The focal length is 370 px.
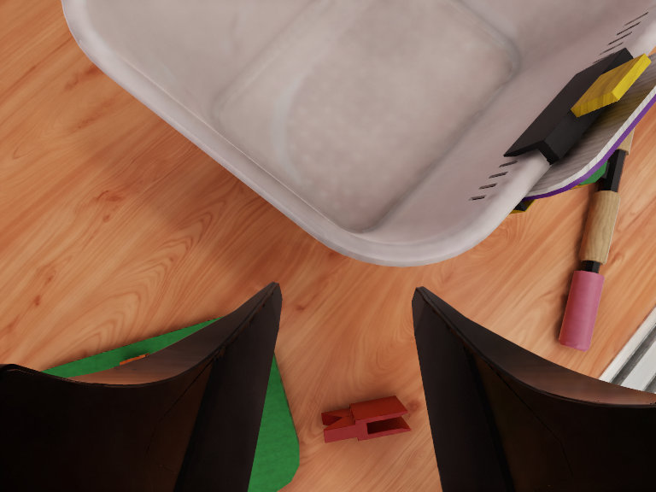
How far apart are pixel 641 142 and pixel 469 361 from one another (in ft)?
1.495

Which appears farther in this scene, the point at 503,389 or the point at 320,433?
the point at 320,433

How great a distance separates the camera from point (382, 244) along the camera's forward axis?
202 mm

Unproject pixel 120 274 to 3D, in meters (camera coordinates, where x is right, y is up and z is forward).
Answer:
(-0.196, -0.027, 0.352)

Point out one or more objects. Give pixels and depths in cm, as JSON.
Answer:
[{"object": "red block", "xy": [382, 423], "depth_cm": 32.5}, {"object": "pink cylinder", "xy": [585, 318], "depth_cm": 34.9}]

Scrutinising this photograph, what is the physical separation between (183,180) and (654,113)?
50.2cm

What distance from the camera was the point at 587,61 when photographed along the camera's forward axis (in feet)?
0.879

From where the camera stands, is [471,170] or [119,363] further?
[119,363]

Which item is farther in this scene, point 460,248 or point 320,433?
point 320,433

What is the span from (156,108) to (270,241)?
0.603 feet

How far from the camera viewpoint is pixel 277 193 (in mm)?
197

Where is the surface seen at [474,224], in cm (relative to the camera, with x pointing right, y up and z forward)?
(8.1, 1.2, 20.7)

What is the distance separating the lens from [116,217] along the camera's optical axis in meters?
0.358

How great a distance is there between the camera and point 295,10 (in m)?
0.373

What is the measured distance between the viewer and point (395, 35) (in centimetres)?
39.4

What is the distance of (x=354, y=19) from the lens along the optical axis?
39.3cm

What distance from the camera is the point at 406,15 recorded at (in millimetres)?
397

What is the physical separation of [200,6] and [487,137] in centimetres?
25.1
